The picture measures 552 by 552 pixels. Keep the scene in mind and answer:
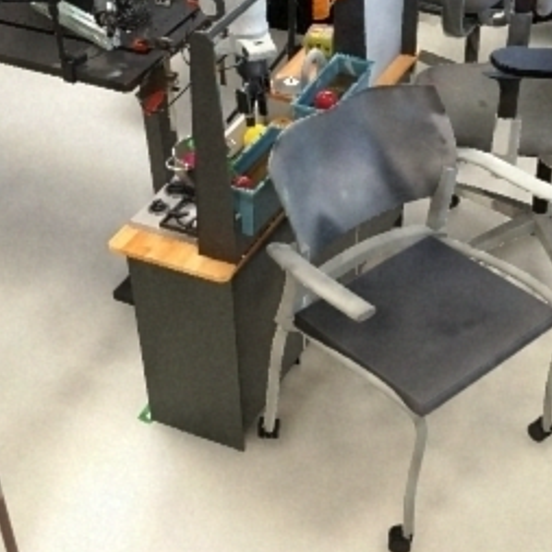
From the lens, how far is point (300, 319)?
8.148ft

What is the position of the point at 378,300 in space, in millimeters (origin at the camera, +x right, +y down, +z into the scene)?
(224, 53, 2522)

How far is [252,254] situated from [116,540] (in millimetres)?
715

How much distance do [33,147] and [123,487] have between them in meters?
1.586

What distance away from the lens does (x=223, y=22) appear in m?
2.194

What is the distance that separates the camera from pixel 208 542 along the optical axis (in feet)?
8.455

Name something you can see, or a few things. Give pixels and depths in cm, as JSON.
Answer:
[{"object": "office chair", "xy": [502, 116], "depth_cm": 282.5}, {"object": "guest chair", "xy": [413, 321], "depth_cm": 246.1}]

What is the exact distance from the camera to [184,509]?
265.5 centimetres

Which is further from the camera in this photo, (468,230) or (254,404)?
(468,230)

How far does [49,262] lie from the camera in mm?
3414

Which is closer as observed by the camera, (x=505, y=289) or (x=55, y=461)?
(x=505, y=289)

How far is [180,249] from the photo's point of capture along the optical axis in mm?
2484

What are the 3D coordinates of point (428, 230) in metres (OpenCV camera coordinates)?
(0.362, -0.108, 2.730)

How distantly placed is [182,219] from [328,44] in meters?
0.787

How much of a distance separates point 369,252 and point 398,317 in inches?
10.21

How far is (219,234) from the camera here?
7.886 ft

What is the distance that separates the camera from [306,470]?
273.7 cm

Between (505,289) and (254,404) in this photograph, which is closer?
(505,289)
